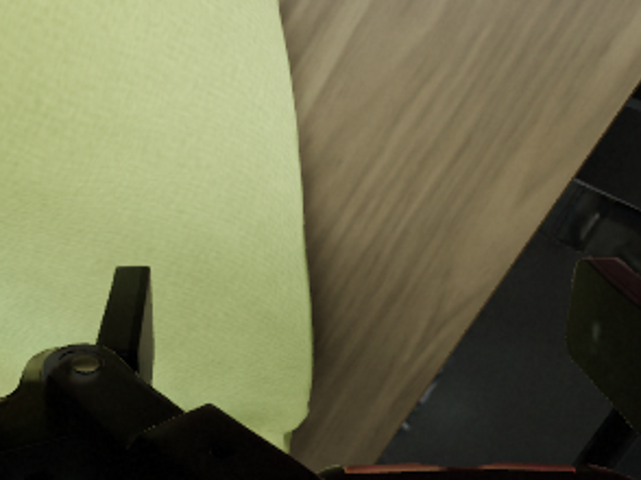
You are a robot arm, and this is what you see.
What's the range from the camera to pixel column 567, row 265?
Maybe 115.0 centimetres.

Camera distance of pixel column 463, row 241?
32.4 centimetres or so.

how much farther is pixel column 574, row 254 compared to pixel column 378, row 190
Looks like 83.7 centimetres.

